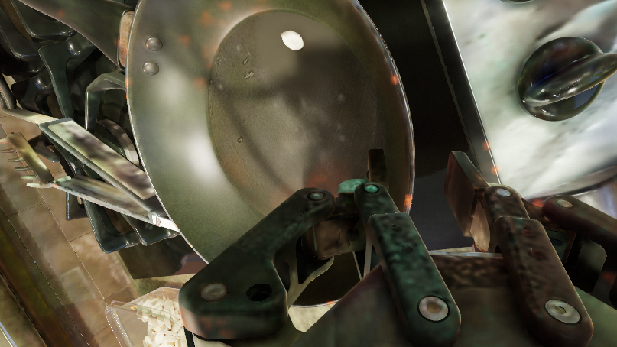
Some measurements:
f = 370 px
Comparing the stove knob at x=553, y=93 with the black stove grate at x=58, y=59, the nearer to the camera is the stove knob.
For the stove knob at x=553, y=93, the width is 1.8 inches.
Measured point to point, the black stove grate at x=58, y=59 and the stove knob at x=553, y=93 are 17.1 inches apart.
